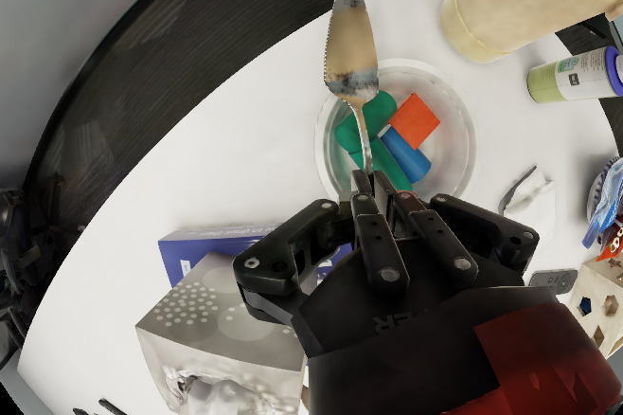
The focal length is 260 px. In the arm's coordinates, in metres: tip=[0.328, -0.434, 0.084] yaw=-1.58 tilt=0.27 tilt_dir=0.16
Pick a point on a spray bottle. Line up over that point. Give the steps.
Spray bottle: at (591, 80)
Spot straight below the gripper: (353, 167)
Error right in the picture ~ 0.239 m
Error up in the picture ~ 0.090 m
Picture right, in the arm's axes = (cos(yaw), sin(yaw)) = (cos(-1.58), sin(-1.58)) = (-0.009, -1.000)
Picture up, in the arm's axes = (-sin(yaw), cos(yaw)) = (1.000, -0.009)
Move = error right * picture right + error up * picture up = 0.239 * (-0.009, -1.000) + 0.090 * (1.000, -0.009) = (0.088, -0.240) m
Goal = tip + move = (0.328, -0.434) + (0.088, -0.240) = (0.416, -0.674) m
Distance to move = sqrt(0.088**2 + (-0.240)**2) = 0.256 m
Lined up before the move (within 0.02 m)? 0.256 >= 0.02, so no
